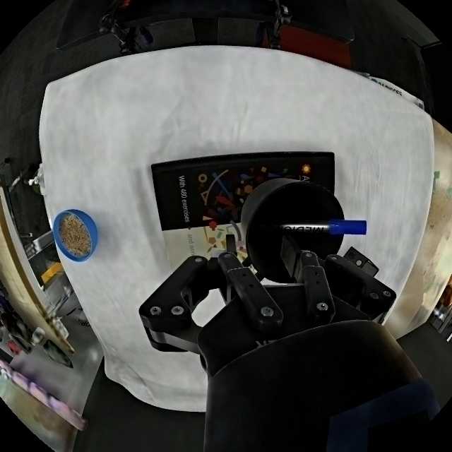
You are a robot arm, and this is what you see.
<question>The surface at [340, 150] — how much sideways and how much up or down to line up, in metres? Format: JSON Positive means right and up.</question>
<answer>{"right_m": 0.176, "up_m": 0.099}</answer>
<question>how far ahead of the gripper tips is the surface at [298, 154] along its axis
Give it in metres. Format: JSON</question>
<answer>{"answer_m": 0.124}</answer>
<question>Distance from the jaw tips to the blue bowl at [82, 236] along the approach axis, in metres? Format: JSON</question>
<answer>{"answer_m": 0.102}</answer>
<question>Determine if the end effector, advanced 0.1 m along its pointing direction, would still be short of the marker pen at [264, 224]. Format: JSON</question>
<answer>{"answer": false}</answer>
